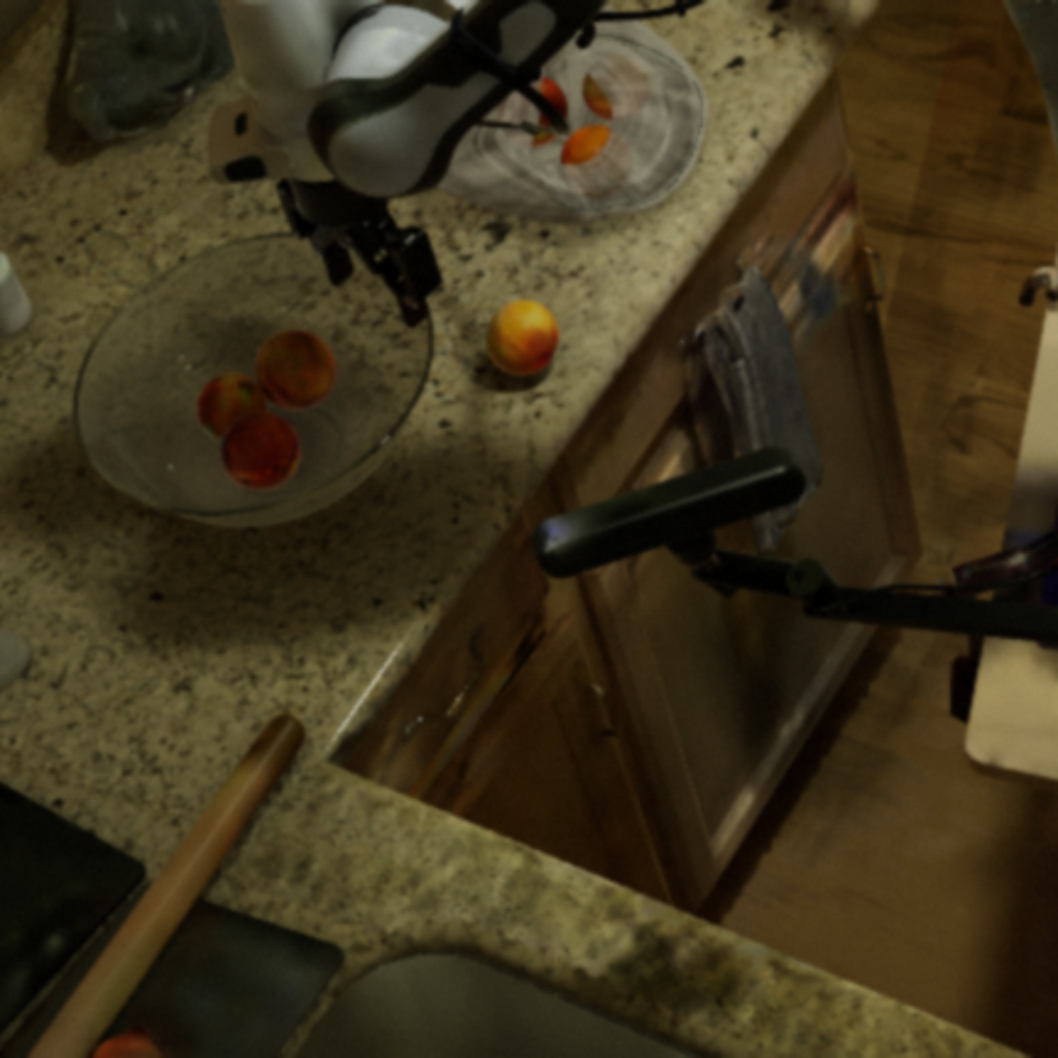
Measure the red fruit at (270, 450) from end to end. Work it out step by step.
Actual span ≈ 6.4 cm
Endpoints: (220, 450), (301, 450)
Span in pixels = 301 - 220 = 81 px
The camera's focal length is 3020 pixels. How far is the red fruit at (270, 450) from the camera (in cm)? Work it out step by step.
Distance = focal length * actual span / span in pixels = 3020 * 6.4 / 81 = 238.6 cm
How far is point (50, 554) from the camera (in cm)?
246.8
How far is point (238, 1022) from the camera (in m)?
2.141
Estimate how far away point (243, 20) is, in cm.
210.1
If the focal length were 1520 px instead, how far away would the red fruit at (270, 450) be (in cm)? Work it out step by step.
Distance = focal length * actual span / span in pixels = 1520 * 6.4 / 81 = 120.1 cm
